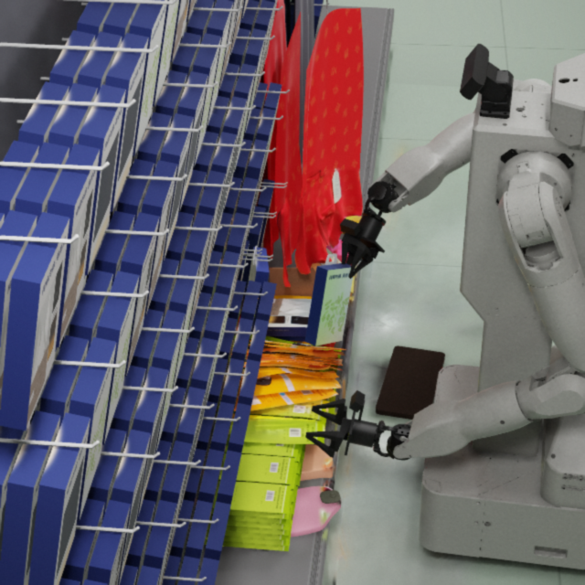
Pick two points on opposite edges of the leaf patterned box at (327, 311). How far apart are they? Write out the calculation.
Real size ~ 21.6 cm
Edges: (322, 344), (337, 257)
Apparent size = sqrt((337 - 322)**2 + (344 - 257)**2) = 88 px
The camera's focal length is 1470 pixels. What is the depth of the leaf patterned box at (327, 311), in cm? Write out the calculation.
Distance from the camera = focal length * real size / apparent size = 1470 * 21.6 / 88 = 360.8 cm
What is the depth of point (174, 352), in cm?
230.3
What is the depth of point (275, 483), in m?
3.407
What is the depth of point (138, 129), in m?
2.056
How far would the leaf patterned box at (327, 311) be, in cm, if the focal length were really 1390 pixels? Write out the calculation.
Distance from the camera = focal length * real size / apparent size = 1390 * 21.6 / 88 = 341.2 cm
